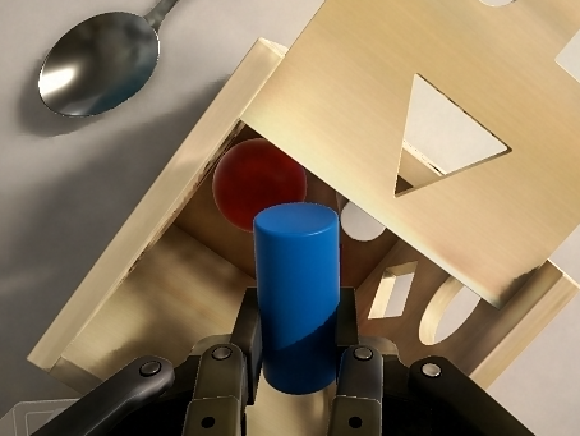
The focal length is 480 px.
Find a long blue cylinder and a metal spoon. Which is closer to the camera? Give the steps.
Long blue cylinder: pixel (307, 299), depth ~ 15.5 cm
Metal spoon: pixel (78, 68), depth ~ 27.2 cm
Comparison: 15.5 < 27.2
Closer: long blue cylinder
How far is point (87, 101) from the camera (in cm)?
27.1
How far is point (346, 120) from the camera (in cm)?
16.4
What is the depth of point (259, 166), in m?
0.241
